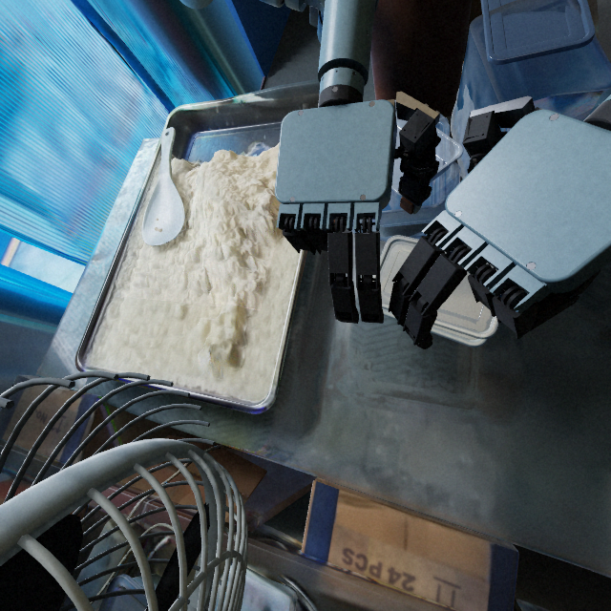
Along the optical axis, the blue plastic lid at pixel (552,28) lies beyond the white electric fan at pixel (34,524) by 263 millimetres.
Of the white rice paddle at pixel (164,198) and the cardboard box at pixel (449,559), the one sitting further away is the white rice paddle.
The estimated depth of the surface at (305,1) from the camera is 346 millimetres.
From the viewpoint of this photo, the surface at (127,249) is 601 millimetres away.
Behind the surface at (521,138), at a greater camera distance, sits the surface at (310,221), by 71 millimetres.
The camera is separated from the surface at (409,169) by 282 millimetres.
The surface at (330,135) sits 288 millimetres from the camera.
